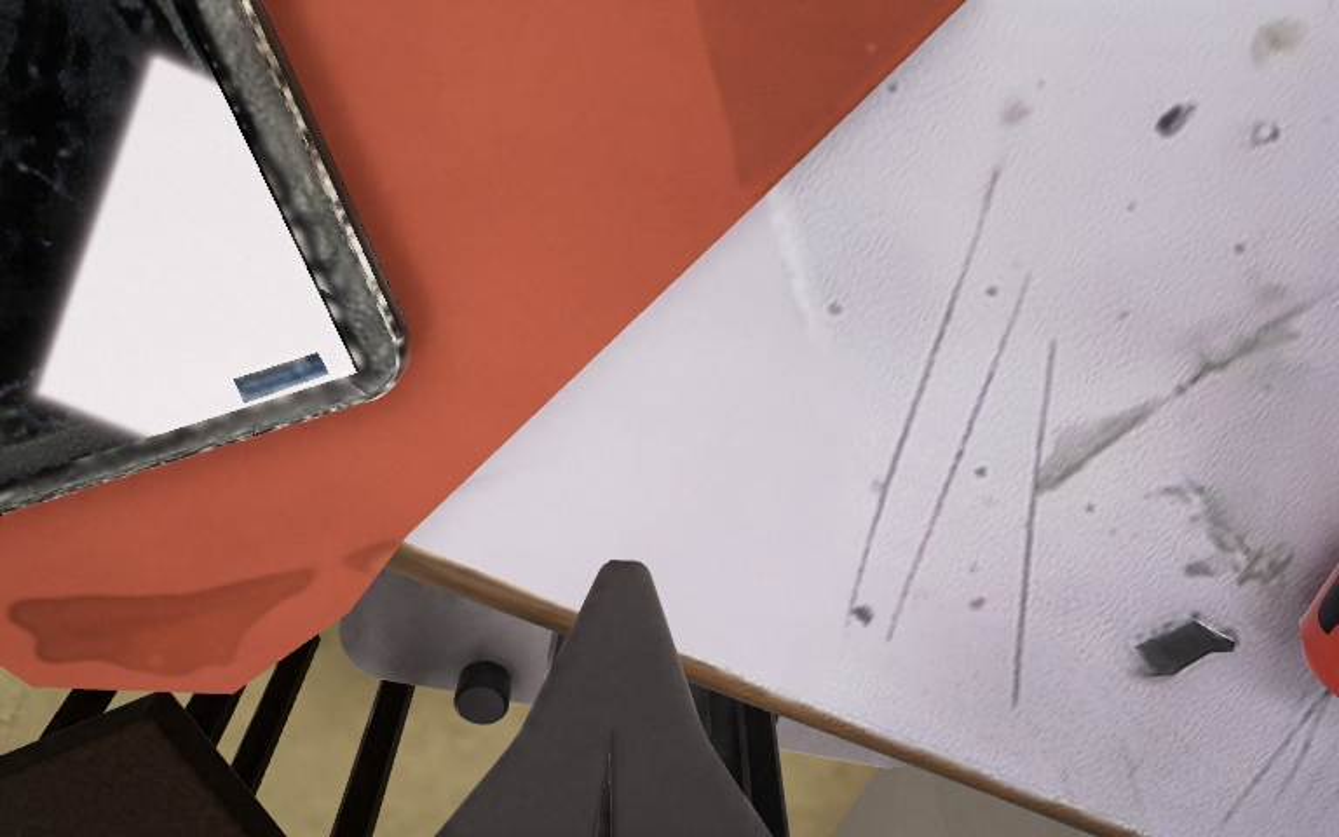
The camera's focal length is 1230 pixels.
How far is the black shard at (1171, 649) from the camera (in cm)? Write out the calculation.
Real span ~ 1.3 cm
Edge pixels: (1142, 661), (1218, 632)
Apparent span = sqrt((1218 - 1142)**2 + (661 - 632)**2) = 81 px
Distance from the camera = focal length * real span / apparent span = 1230 * 1.3 / 81 = 19.7 cm
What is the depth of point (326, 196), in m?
0.167
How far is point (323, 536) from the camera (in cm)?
19.9
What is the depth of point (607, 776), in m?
0.097
